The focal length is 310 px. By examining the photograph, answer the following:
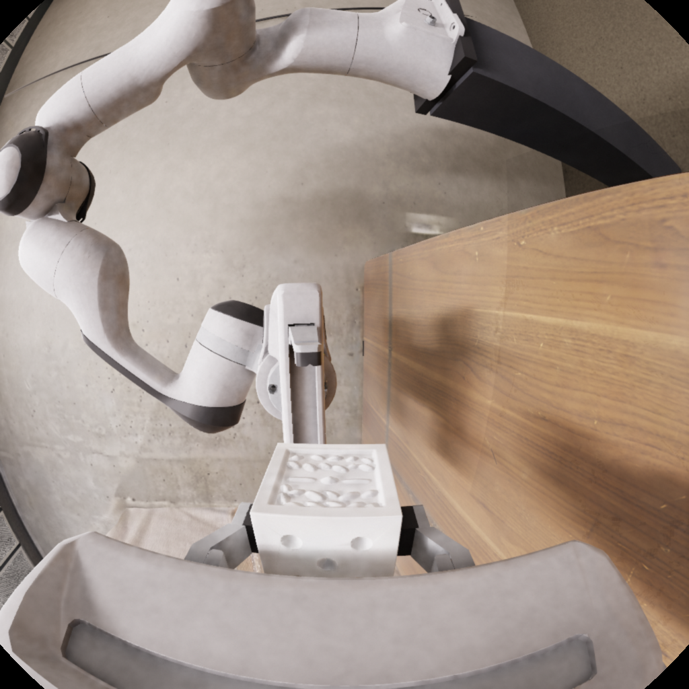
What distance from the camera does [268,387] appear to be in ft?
1.03

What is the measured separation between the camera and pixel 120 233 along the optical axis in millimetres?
717

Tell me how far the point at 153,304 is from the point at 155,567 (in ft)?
2.86

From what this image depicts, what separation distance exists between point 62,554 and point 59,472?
127.2 centimetres

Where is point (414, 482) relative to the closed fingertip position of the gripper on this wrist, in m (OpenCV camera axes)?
(0.142, 0.188, 0.428)

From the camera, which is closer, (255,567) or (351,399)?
(255,567)

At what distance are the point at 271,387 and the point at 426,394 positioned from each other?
0.29 m

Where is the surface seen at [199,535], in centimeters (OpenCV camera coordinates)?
(-41.5, 54.7, 71.9)

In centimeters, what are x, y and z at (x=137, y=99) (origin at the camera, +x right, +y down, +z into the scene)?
(-27.9, -33.1, 26.7)

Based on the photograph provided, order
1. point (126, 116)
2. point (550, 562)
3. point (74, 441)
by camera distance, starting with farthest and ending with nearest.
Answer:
point (74, 441) > point (126, 116) > point (550, 562)

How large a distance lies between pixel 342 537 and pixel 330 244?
2.698 feet

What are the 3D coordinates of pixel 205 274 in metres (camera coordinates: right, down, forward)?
(-0.381, -0.193, 0.791)

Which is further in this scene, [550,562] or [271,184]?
[271,184]

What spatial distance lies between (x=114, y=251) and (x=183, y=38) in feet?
0.94

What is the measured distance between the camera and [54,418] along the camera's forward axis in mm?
742

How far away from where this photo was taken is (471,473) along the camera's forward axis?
0.38m

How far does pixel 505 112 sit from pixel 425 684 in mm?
618

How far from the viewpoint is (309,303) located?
252mm

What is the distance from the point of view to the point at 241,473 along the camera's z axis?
903 mm

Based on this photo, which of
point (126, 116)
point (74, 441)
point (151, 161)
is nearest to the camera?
point (126, 116)

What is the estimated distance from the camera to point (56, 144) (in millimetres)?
228

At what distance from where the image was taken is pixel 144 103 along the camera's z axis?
0.940ft

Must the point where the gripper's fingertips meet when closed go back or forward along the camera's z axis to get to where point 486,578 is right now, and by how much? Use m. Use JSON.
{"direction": "back", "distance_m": 0.059}

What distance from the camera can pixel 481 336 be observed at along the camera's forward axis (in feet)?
1.18

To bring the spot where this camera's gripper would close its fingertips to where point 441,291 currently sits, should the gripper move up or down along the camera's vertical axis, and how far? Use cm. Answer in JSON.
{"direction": "up", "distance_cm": 15.9}

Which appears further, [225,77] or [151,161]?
[151,161]

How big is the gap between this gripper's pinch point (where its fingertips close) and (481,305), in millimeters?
313
